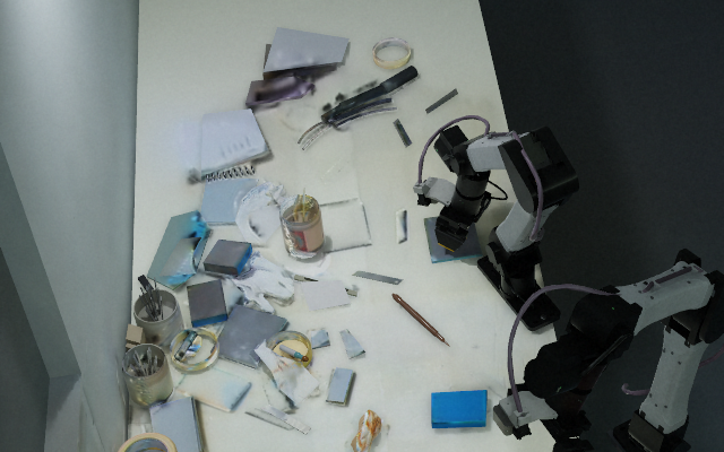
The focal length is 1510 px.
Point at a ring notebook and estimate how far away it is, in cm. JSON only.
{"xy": [230, 132], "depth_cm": 319.9}
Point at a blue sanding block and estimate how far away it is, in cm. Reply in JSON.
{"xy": [446, 403], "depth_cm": 265.1}
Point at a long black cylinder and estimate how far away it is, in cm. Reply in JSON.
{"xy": [404, 74], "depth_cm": 326.1}
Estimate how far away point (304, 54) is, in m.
3.345
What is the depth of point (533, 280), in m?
2.796
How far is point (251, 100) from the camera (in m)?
3.271
